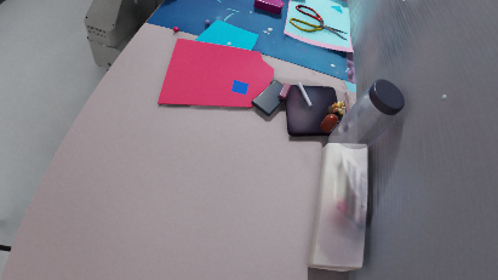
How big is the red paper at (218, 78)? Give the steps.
True span ≈ 22.8 cm
Edge pixels: (167, 70), (267, 86)
Apparent span = √((267 - 167)² + (86 - 70)²) = 101 px
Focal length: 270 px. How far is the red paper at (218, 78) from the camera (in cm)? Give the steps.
Depth = focal length · true span / apparent span = 270 · 22.8 / 101 = 61.0 cm
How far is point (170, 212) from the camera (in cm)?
41.6
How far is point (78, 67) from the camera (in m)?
1.445
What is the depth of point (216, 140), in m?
0.513
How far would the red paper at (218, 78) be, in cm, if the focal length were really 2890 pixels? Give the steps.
Depth = focal length · true span / apparent span = 2890 · 22.8 / 101 = 652.4 cm
